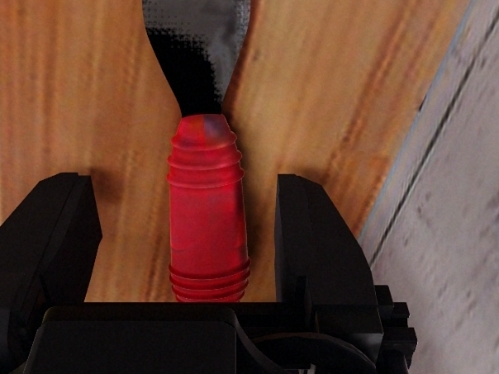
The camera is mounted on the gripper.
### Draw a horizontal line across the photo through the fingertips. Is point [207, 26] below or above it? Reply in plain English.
Point [207, 26] appears above the fingertips in the photo.

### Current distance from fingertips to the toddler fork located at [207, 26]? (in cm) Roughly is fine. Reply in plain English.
Straight-line range from the fingertips to the toddler fork located at [207, 26]: 5 centimetres.

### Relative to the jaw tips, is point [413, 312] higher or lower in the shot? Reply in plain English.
Point [413, 312] is lower in the shot.

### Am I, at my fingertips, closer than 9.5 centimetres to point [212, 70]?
yes

